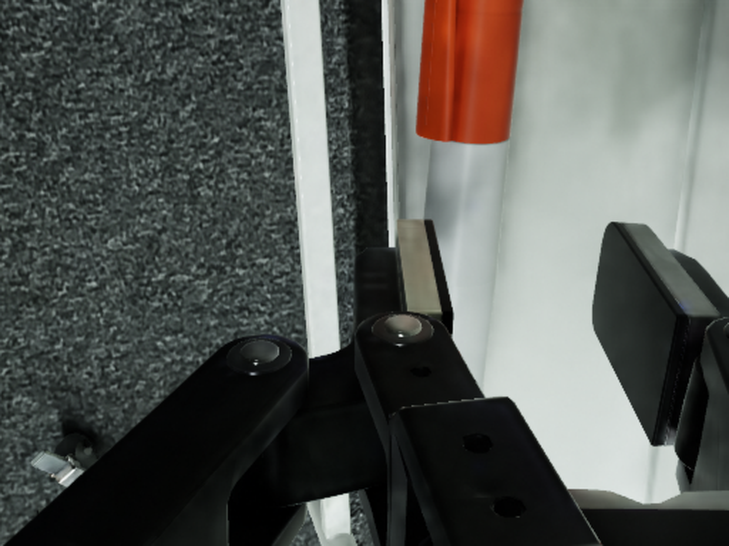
In camera coordinates, the spot at pixel [538, 86] has a depth of 18.3 centimeters.
The estimated depth of the spot at pixel [469, 31] from the camera is 15.8 centimeters.
The distance from the camera to the spot at pixel [328, 482] is 11.1 centimeters.
From the viewpoint of this photo, the spot at pixel [390, 279] is 13.8 centimeters away.
The scene depth at the spot at pixel [214, 262] is 89.2 centimeters.
